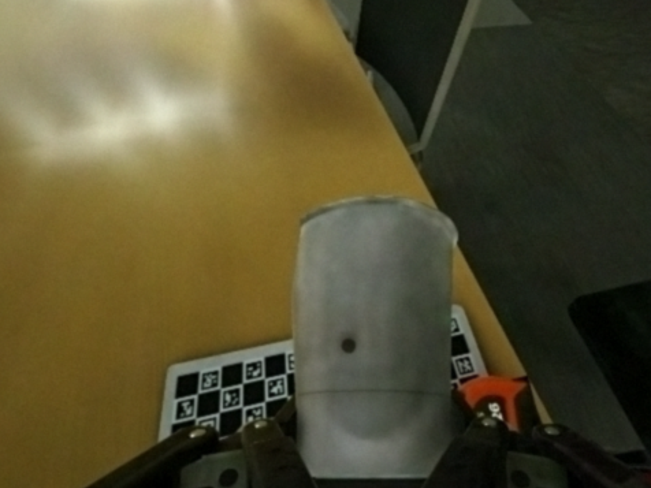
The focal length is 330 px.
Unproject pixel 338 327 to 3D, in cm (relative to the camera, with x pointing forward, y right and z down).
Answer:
(12.9, 0.8, 3.2)

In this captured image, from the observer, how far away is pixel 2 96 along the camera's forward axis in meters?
0.652

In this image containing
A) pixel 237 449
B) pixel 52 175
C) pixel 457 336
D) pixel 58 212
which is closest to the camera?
pixel 237 449

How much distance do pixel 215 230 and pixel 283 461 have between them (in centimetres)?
38.1

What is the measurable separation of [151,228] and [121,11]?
2.111 ft

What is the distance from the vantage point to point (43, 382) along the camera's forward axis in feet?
1.224

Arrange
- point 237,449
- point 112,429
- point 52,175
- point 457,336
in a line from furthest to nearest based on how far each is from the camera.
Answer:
point 52,175 → point 112,429 → point 457,336 → point 237,449

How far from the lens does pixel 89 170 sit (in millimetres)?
528

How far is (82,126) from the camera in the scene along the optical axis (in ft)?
1.921

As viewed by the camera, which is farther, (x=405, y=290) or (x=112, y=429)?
(x=112, y=429)

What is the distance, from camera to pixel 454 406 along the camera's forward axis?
0.128 metres

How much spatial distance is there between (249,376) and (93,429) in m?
0.136

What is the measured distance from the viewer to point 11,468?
338 mm

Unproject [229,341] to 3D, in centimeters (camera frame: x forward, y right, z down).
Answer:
(36.4, -8.8, 9.7)

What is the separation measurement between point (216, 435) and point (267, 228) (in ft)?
1.073

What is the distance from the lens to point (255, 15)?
747mm

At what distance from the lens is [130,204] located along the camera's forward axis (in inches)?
19.03

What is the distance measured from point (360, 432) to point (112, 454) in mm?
308

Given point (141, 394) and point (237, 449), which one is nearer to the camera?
point (237, 449)

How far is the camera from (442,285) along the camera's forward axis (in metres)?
0.139

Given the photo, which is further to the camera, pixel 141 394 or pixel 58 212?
pixel 58 212

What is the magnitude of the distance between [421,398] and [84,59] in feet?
2.788

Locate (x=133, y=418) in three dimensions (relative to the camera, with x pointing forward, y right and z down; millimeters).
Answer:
(341, -161, 155)
